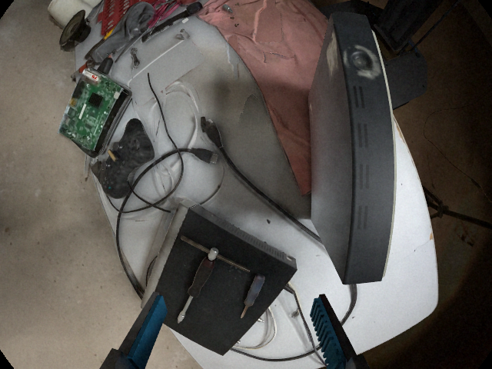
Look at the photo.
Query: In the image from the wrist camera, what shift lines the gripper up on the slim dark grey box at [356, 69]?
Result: right 7.8 cm, up 14.6 cm
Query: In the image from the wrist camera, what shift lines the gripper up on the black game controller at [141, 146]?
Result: left 17.6 cm, up 8.9 cm
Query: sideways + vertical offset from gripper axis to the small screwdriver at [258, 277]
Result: right 2.3 cm, down 9.2 cm
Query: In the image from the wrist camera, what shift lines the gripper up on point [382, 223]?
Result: right 9.3 cm, up 4.7 cm
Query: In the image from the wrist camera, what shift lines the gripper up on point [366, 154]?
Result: right 7.9 cm, up 9.0 cm
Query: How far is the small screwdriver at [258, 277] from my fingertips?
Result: approx. 17.2 cm
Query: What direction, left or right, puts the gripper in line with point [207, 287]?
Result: left
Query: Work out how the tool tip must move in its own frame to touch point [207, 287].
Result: left 5.9 cm, down 13.5 cm, forward 16.8 cm
